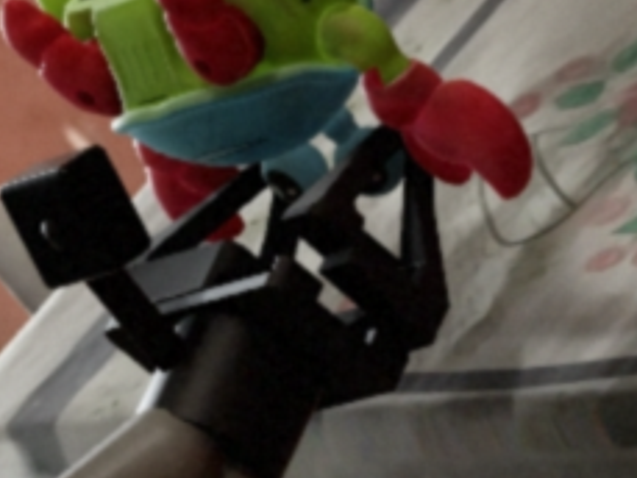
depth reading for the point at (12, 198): 2.5 metres.
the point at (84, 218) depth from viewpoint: 2.5 metres.
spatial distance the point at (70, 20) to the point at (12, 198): 0.1 metres.
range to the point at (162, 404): 2.5 metres.
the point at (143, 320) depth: 2.5 metres.
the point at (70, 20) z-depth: 2.6 metres.
